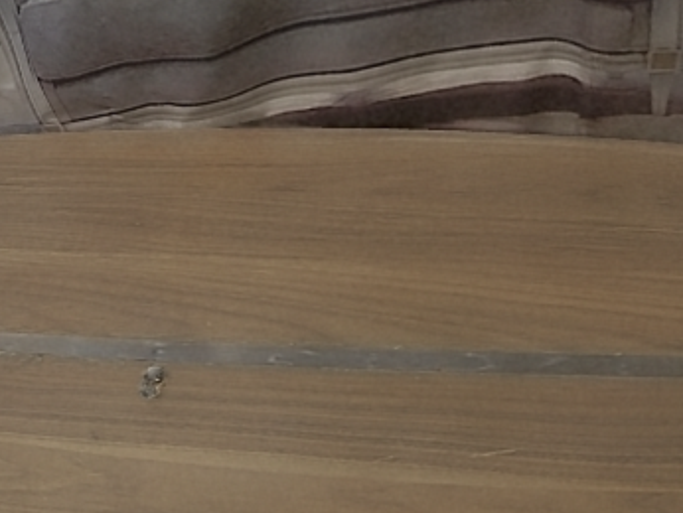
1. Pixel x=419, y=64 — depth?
66.7 centimetres
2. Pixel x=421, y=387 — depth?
47.5 centimetres
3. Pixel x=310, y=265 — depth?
56.4 centimetres
